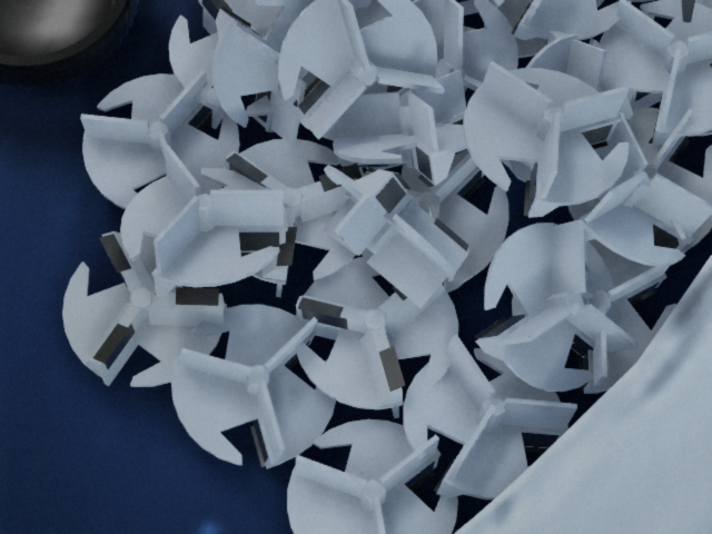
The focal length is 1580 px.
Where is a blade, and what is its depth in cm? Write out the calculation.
Pixel: (581, 122)
Endpoints: (463, 128), (627, 161)
Apparent size = sqrt((627 - 463)**2 + (161 - 128)**2) = 167 px
Physical size ~ 4.2 cm
Depth = focal length * physical size / apparent size = 1580 * 4.2 / 167 = 39.7 cm
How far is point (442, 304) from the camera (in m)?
0.407
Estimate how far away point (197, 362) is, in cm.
39.4
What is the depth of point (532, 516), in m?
0.359
